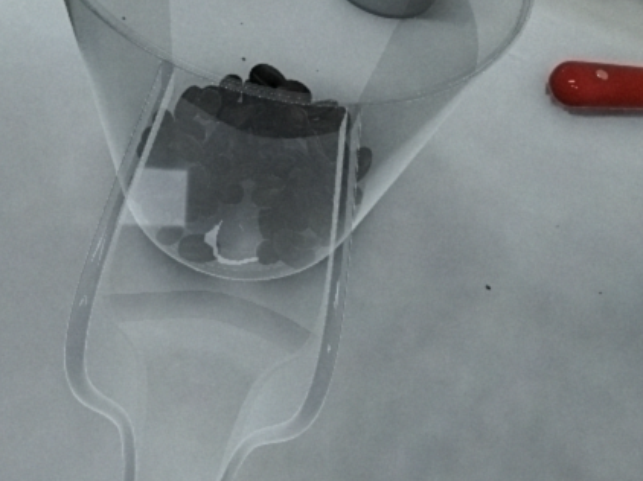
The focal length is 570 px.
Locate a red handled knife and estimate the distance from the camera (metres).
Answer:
(642, 92), 0.207 metres

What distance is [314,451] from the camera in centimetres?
13.8

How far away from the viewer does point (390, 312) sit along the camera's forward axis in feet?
0.515

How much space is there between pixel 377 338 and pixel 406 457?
28mm

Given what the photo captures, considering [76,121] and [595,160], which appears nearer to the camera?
[76,121]

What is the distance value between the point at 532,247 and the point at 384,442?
0.075 m

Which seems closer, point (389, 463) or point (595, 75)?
point (389, 463)

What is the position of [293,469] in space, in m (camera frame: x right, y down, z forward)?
(-0.006, 0.050, 0.135)

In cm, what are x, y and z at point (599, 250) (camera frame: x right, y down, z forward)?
(8.6, 0.2, 18.3)

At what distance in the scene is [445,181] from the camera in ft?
0.593

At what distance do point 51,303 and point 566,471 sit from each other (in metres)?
0.131

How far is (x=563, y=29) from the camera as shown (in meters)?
0.230

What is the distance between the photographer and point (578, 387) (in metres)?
0.160

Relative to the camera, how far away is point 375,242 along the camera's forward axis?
165 millimetres

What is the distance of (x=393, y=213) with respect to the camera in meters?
0.171

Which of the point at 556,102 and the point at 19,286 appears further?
the point at 556,102

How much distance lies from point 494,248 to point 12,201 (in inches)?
5.30

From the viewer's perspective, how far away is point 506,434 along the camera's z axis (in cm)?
15.0
